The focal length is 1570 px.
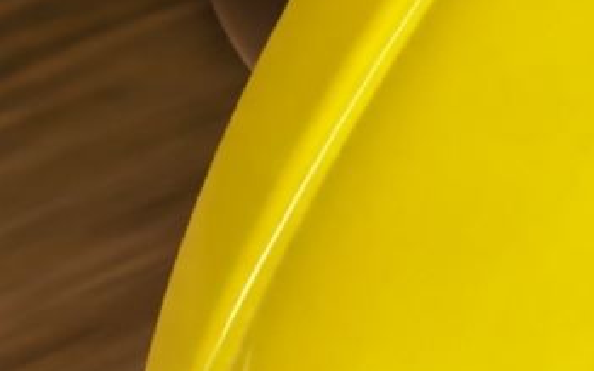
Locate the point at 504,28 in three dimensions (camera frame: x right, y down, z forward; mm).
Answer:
(13, -10, 96)

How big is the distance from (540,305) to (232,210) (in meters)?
0.042

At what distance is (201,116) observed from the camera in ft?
0.654

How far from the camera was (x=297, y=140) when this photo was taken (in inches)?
2.72

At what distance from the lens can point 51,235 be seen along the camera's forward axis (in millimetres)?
200

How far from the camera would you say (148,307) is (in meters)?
0.214

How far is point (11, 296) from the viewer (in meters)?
0.203

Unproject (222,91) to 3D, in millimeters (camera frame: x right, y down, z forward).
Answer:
(-9, -12, 199)

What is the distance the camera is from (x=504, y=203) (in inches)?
4.09

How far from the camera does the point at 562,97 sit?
3.95 inches

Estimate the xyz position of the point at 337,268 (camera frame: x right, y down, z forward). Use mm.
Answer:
(3, 5, 102)

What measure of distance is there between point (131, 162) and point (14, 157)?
0.052 feet

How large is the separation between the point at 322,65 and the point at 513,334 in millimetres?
47

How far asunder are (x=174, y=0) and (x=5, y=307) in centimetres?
4.7

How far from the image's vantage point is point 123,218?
8.01 inches

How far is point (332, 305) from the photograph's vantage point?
10.4 centimetres
